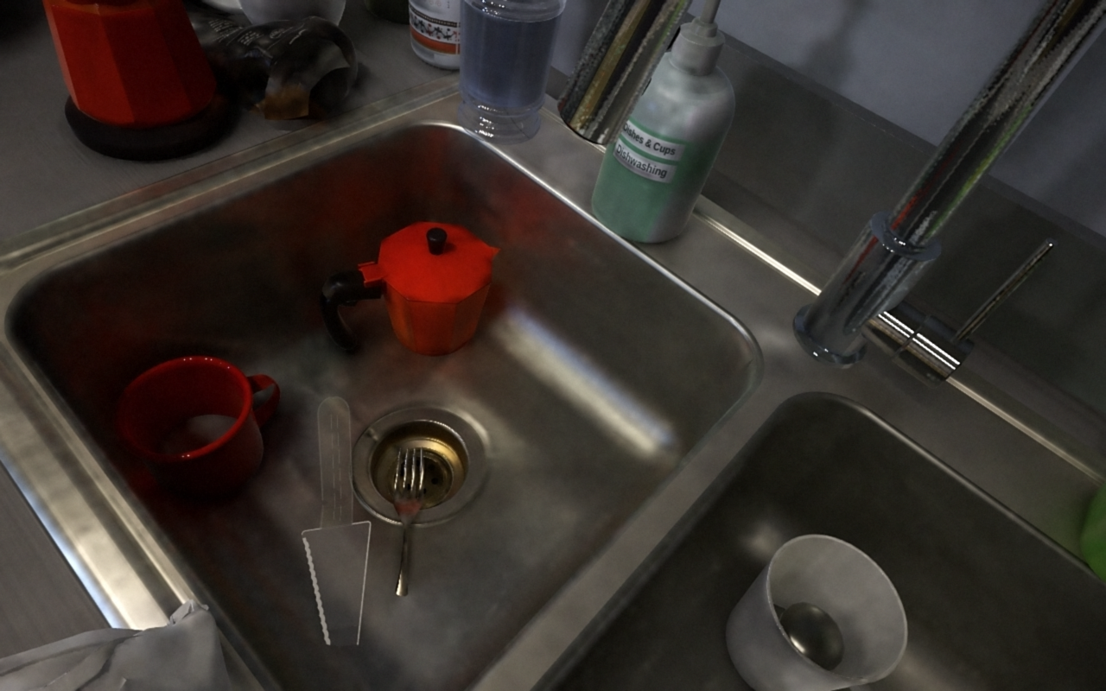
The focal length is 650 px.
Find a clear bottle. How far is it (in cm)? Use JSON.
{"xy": [503, 53], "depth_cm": 50.0}
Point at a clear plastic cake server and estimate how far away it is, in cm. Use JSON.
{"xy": [345, 539], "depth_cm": 49.7}
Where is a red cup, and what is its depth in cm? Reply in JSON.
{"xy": [166, 393], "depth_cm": 51.1}
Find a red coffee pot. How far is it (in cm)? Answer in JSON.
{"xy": [422, 268], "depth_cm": 56.8}
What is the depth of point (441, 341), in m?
0.614
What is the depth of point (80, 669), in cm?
21.8
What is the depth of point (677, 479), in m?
0.386
